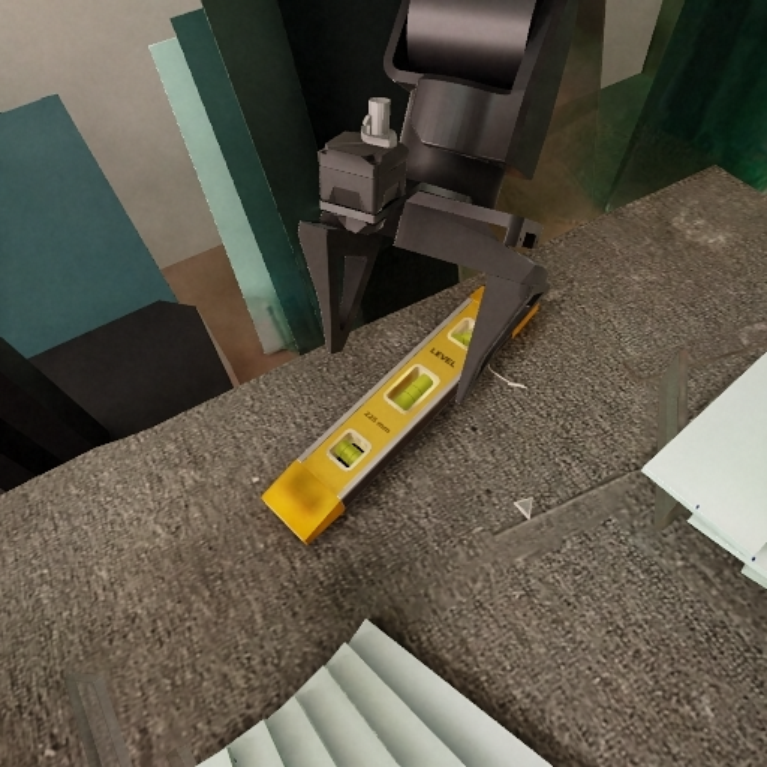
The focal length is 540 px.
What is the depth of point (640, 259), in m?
0.404
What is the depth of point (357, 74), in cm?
82.7
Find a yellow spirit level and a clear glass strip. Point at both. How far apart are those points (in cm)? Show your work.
Yellow spirit level: at (313, 486), depth ≈ 31.3 cm
Clear glass strip: at (81, 692), depth ≈ 25.8 cm
Difference across the image ≈ 13.7 cm
Depth difference = 31.3 - 25.8 = 5.5 cm
Total distance = √(difference across the image² + depth difference²) = √(13.7² + 5.5²) = 14.8 cm
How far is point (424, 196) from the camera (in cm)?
25.4
